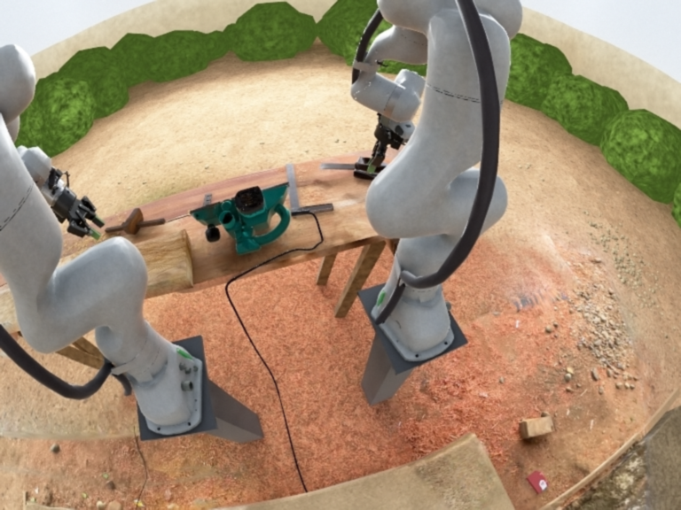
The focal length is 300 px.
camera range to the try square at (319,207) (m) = 0.953
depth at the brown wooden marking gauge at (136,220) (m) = 0.879
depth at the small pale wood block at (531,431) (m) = 1.024
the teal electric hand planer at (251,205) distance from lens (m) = 0.754
